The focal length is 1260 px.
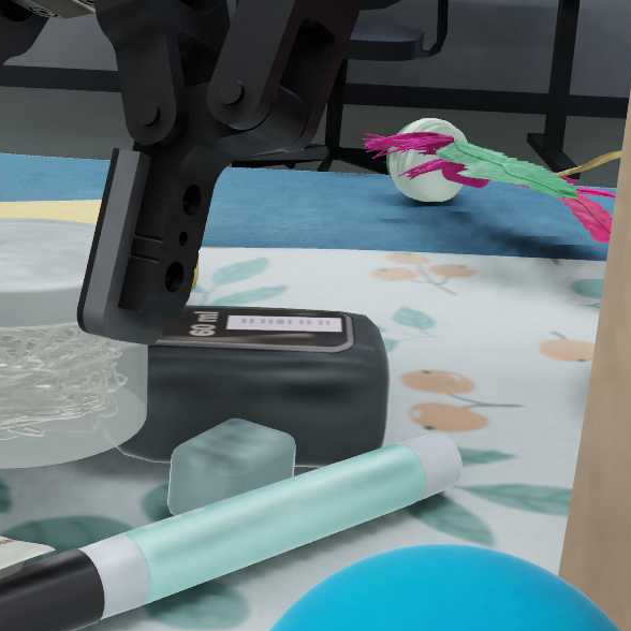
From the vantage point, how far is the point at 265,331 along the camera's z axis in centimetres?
33.3

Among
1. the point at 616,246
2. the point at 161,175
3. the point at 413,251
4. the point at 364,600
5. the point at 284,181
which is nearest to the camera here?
the point at 364,600

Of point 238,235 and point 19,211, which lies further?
point 238,235

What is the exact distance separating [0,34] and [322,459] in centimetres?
13.1

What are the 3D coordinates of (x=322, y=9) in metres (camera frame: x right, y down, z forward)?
(0.001, -0.059, 0.244)

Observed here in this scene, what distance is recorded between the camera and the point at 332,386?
32.0 cm

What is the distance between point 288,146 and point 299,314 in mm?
98

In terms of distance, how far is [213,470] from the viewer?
296 millimetres

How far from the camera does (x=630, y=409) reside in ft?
0.696

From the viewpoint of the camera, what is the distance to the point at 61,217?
464 millimetres

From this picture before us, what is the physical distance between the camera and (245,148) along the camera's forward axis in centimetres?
25.3

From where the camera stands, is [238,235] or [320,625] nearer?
[320,625]

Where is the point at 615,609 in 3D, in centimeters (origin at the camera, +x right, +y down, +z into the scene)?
(5.2, 5.1, 21.7)

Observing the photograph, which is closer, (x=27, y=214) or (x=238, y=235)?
(x=27, y=214)

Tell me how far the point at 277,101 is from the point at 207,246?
0.982 ft

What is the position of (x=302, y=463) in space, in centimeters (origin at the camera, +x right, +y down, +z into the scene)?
(-0.4, 3.9, 32.8)

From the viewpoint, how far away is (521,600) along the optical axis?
0.529ft

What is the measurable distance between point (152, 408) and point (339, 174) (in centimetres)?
38.8

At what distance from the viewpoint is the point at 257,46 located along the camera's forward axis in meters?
0.238

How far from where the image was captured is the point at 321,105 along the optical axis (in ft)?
0.840

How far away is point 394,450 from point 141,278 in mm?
90

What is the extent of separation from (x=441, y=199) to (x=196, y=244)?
38.2 centimetres

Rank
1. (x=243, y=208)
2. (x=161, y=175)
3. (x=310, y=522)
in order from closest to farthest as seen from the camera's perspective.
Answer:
(x=161, y=175) → (x=310, y=522) → (x=243, y=208)
